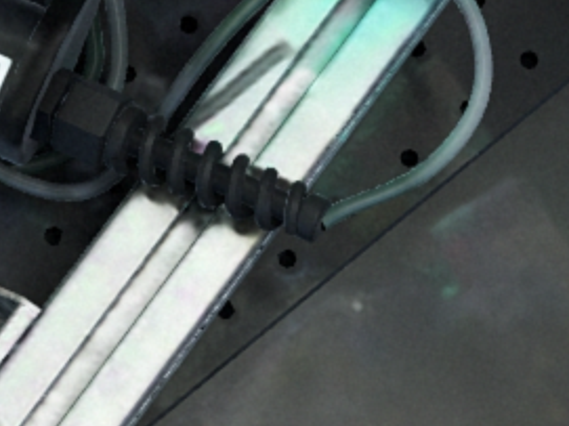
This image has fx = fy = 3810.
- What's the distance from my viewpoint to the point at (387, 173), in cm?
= 117.0
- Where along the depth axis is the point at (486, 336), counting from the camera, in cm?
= 117.3
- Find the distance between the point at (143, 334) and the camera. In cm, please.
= 110.9
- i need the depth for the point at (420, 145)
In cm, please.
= 117.4
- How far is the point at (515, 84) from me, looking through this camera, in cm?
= 118.2
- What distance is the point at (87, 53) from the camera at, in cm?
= 115.5
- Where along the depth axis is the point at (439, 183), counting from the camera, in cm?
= 117.1
